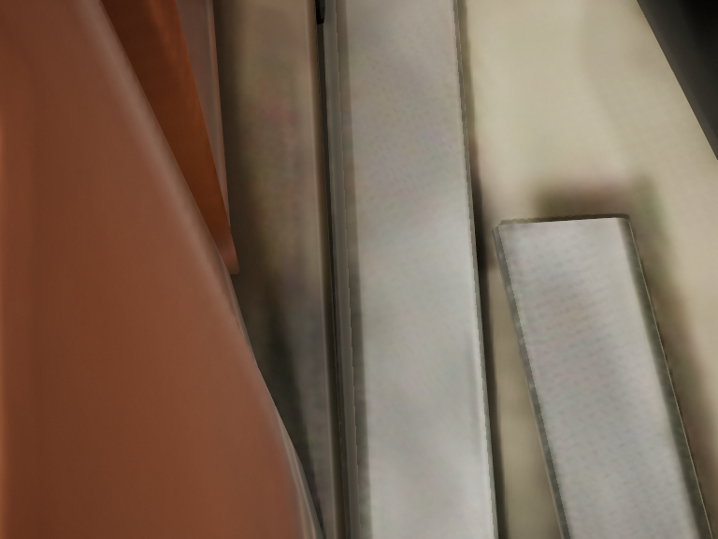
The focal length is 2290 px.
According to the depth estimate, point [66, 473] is 302 millimetres from the camera.
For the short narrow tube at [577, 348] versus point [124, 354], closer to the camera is point [124, 354].
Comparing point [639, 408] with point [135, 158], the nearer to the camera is point [135, 158].
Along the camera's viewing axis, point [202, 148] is 446 millimetres out.
